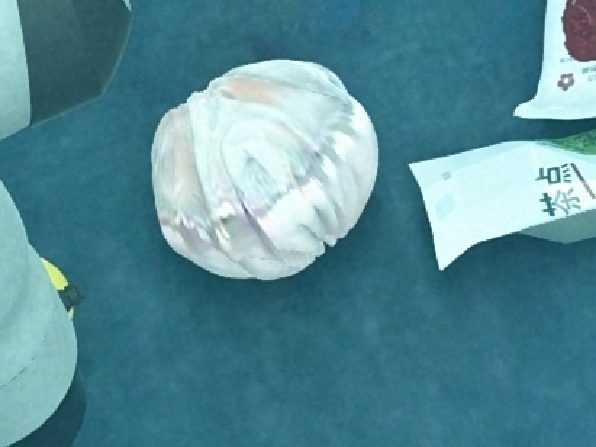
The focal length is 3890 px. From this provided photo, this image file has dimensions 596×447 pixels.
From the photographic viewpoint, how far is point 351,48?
1.961 m

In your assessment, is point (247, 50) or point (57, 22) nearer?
point (57, 22)

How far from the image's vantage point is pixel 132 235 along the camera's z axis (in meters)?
1.930

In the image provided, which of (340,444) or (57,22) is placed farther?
(340,444)

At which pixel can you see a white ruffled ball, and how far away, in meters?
(225, 206), 1.828 meters

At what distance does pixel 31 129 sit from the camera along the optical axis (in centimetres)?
197.2

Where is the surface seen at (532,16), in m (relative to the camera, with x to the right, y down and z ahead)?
(0.118, -0.104, 1.951)

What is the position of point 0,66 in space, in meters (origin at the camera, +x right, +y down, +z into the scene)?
(-0.121, -0.064, 1.590)

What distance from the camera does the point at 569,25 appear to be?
1911 mm

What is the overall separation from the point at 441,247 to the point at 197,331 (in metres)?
0.137

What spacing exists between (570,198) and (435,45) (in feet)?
0.512

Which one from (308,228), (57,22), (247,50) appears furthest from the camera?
(247,50)

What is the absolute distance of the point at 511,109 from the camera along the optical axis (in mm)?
1927

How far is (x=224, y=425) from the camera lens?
6.131 ft

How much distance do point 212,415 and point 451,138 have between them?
186 millimetres

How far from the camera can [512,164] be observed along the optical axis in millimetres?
1849

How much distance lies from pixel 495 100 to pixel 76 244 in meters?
0.220

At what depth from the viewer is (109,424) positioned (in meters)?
1.880

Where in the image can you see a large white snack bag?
(569, 177)
